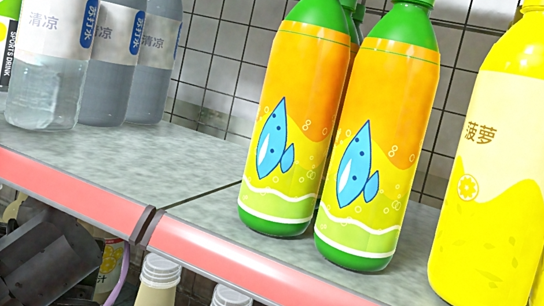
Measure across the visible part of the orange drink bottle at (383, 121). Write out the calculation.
Real size ≈ 6.1 cm
Opposite edges: (342, 111), (425, 132)
Apparent size = sqrt((425 - 342)^2 + (132 - 111)^2) = 86 px
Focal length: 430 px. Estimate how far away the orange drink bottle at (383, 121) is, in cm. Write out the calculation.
Distance = focal length * real size / apparent size = 430 * 6.1 / 86 = 30.5 cm
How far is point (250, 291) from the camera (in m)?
0.29
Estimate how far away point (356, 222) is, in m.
0.30
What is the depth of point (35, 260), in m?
0.37
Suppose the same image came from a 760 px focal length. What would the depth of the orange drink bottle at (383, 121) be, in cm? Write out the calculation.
Distance = focal length * real size / apparent size = 760 * 6.1 / 86 = 53.9 cm
